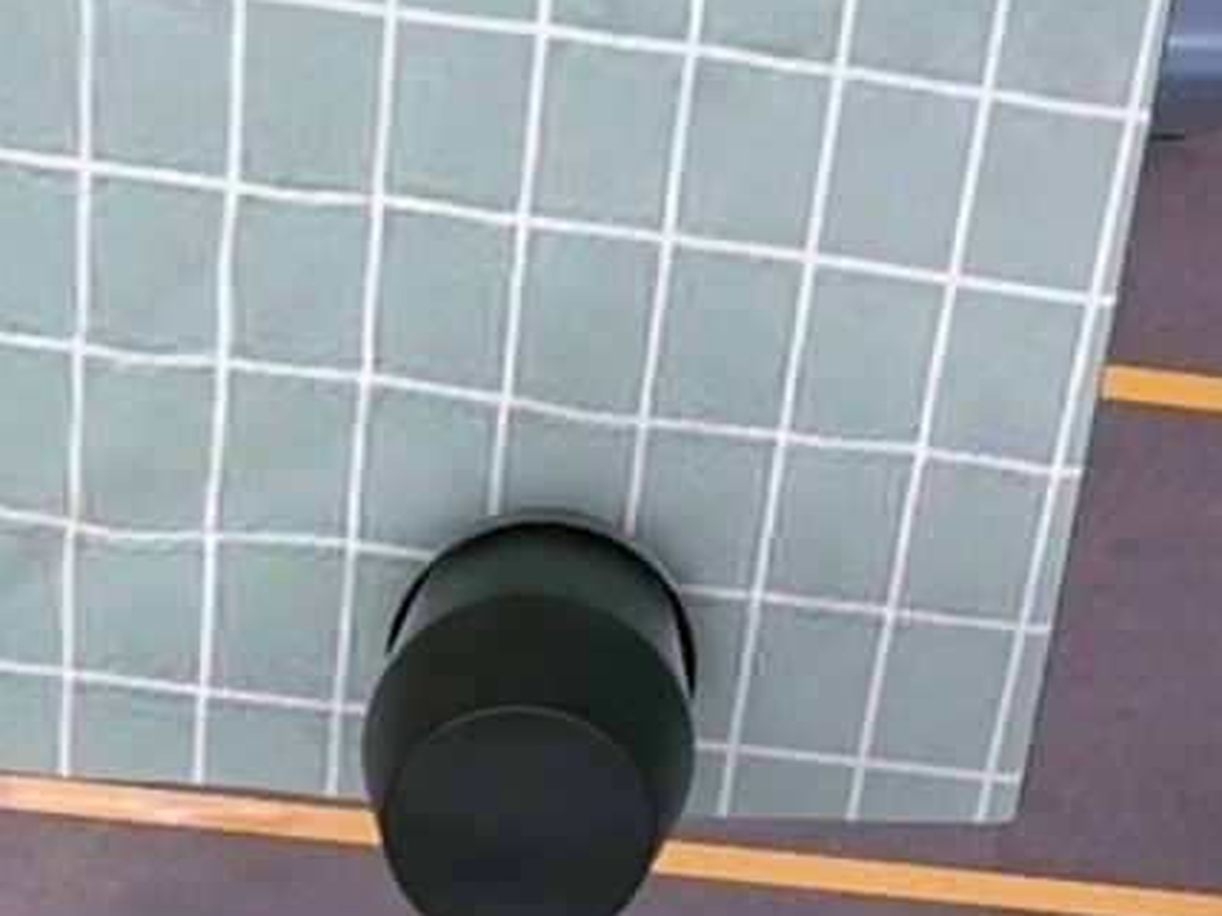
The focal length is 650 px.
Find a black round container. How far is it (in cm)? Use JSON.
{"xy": [593, 731], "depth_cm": 11.6}
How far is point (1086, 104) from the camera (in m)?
0.172
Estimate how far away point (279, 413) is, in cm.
18.1
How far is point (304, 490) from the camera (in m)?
0.184
